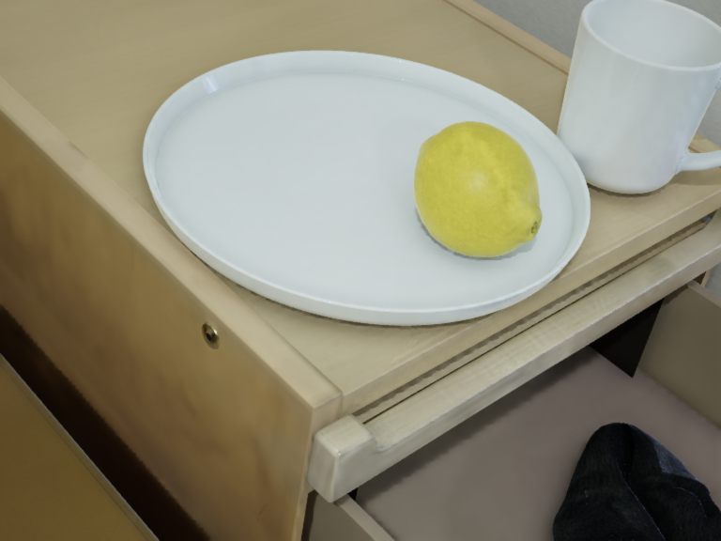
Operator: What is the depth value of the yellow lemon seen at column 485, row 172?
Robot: 588 mm
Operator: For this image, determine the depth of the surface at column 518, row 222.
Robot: 599 mm
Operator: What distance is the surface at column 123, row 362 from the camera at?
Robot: 675 mm
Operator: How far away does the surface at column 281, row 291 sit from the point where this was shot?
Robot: 565 mm
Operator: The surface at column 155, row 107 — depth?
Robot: 713 mm
